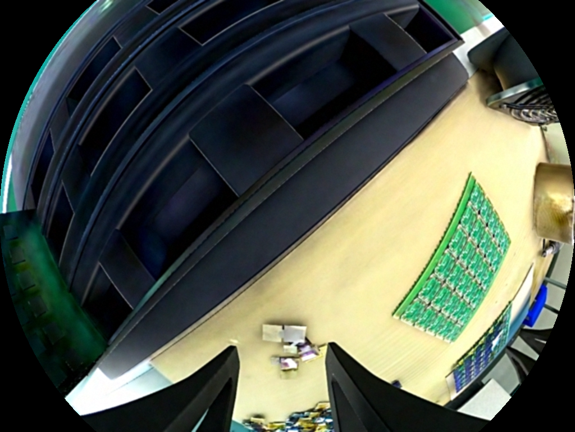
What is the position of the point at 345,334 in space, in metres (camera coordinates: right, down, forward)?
(0.037, 0.075, 0.107)

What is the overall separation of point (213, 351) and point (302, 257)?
9.3 cm

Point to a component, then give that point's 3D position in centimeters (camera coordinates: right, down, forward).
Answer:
[270,331], at (-1.0, 6.7, 10.2)

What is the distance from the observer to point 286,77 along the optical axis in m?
0.07

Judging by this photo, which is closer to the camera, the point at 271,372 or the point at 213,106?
the point at 213,106

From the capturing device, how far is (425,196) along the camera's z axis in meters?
0.10

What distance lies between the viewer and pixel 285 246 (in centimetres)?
9.1

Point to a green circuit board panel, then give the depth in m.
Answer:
(459, 277), 0.102 m

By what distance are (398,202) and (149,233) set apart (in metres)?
0.13

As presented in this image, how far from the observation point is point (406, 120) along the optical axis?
84 millimetres

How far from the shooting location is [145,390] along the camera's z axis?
0.12 metres

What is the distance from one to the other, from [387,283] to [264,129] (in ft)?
0.34

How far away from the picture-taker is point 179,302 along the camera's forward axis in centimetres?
9.5

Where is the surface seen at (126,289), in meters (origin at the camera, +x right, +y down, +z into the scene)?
(-0.077, 0.035, 0.068)

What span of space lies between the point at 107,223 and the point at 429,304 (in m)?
0.20

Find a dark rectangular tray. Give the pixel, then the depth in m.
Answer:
(197, 203), 0.089 m

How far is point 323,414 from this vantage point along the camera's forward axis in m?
0.11

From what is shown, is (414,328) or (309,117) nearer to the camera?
(309,117)

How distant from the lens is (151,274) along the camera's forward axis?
0.07 meters
